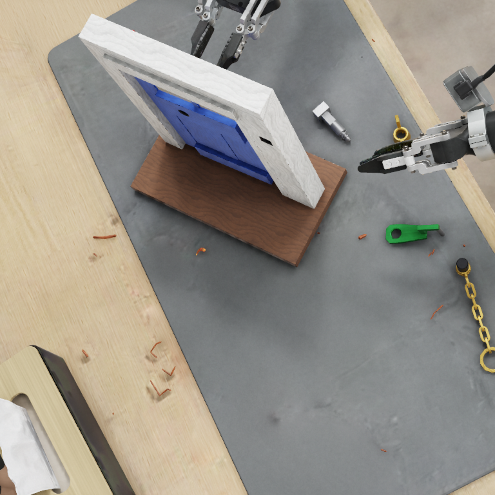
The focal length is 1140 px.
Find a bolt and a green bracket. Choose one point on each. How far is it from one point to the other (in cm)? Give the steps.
Bolt: pixel (336, 127), depth ≈ 147.0 cm
Green bracket: pixel (416, 235), depth ≈ 140.6 cm
Difference across the image ≈ 16.9 cm
Depth difference = 147.0 - 140.6 = 6.4 cm
Distance = √(difference across the image² + depth difference²) = √(16.9² + 6.4²) = 18.1 cm
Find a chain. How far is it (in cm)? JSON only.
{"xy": [462, 262], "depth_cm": 136.0}
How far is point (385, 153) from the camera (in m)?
1.274
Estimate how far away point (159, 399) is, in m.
1.441
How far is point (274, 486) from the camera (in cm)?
137.3
